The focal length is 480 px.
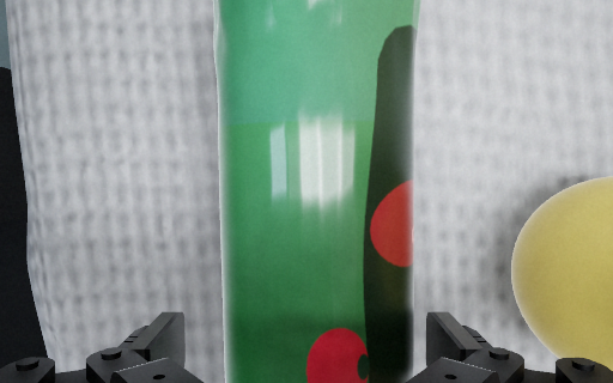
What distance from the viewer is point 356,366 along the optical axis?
143 mm

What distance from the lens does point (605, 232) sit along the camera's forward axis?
0.149 m

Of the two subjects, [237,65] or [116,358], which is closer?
[116,358]

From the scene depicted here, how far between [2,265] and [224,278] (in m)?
0.789

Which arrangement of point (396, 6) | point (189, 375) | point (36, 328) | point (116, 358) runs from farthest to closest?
point (36, 328)
point (396, 6)
point (116, 358)
point (189, 375)

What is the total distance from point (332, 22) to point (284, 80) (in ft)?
0.069

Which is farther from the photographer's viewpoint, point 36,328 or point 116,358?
point 36,328

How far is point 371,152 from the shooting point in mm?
141

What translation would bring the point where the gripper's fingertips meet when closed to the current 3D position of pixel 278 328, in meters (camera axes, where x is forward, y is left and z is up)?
(-0.033, 0.008, 0.011)

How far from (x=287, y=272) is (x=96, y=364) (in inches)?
2.16

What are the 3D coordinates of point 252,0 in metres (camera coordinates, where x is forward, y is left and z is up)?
(0.138, 0.016, 0.055)

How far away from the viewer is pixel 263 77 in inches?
5.49

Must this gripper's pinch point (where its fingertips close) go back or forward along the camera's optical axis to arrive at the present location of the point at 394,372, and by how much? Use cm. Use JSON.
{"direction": "back", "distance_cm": 2.5}

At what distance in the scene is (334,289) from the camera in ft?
0.459

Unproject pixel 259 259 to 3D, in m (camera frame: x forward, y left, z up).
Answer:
(0.144, 0.014, -0.020)

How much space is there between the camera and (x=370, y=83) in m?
0.140

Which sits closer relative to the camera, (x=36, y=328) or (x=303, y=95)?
(x=303, y=95)

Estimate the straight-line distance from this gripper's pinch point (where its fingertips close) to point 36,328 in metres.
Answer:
0.781

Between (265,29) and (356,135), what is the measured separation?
40 mm

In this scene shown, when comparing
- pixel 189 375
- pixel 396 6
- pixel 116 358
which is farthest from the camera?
pixel 396 6

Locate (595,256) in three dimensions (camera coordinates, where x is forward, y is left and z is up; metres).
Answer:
(0.148, -0.089, -0.020)

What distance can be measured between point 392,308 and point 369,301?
0.010 meters

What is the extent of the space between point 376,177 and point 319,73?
0.113ft

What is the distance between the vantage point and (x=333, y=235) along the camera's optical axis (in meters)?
0.139

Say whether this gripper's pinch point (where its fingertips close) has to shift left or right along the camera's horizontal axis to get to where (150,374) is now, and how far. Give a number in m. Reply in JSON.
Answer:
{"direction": "left", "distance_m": 0.033}

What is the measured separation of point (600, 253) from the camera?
14.7cm

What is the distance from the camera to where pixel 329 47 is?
0.445ft
